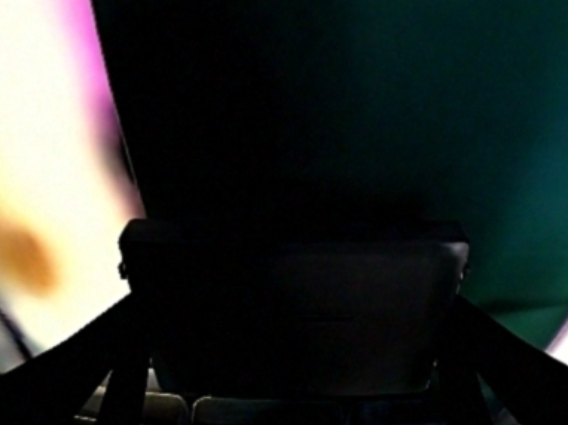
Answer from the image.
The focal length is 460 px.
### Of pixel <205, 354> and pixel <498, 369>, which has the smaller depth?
Pixel <498, 369>

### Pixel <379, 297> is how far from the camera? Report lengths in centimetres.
10.4 centimetres

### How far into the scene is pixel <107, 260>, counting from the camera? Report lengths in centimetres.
15.0 centimetres

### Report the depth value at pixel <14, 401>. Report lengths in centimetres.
6.1 centimetres

